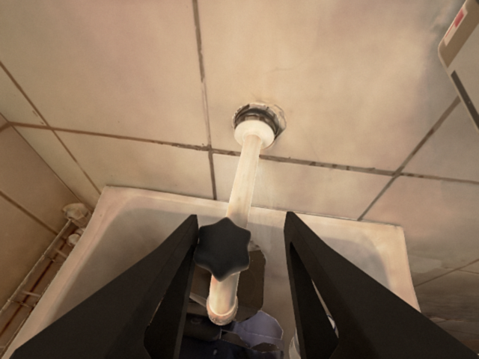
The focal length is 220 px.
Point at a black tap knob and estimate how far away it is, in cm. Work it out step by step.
Pixel: (232, 243)
Edge pixels: (220, 281), (223, 217)
Apparent span = sqrt((223 - 220)^2 + (281 - 217)^2) = 64 px
True span ≈ 3.0 cm
Distance from the camera = focal length * true span / apparent span = 220 * 3.0 / 64 = 10.3 cm
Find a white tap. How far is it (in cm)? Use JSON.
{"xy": [257, 123], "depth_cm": 21.1}
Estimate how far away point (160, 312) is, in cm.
9.1
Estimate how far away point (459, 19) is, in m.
0.122
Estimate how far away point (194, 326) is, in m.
0.391
